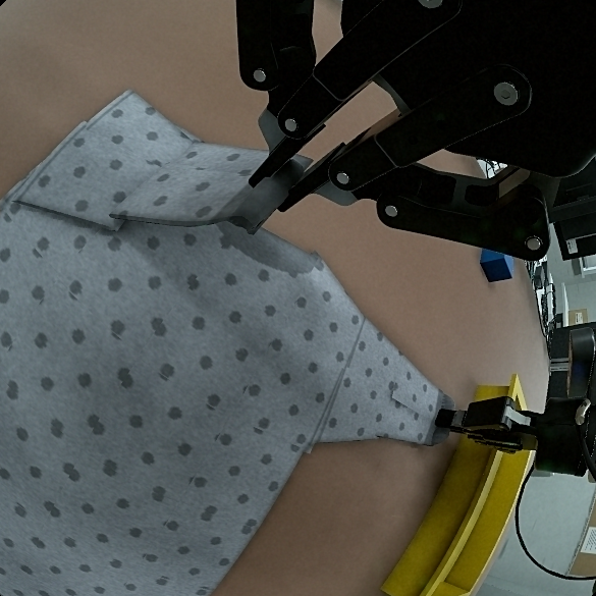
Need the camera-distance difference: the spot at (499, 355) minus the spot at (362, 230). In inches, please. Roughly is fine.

By about 7 inches.

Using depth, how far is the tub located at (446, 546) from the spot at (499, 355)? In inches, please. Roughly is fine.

They're about 15 inches apart.

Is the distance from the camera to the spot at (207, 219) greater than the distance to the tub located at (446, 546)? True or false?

false

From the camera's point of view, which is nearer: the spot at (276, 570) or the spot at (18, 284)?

It's the spot at (18, 284).

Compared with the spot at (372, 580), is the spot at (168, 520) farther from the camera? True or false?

false

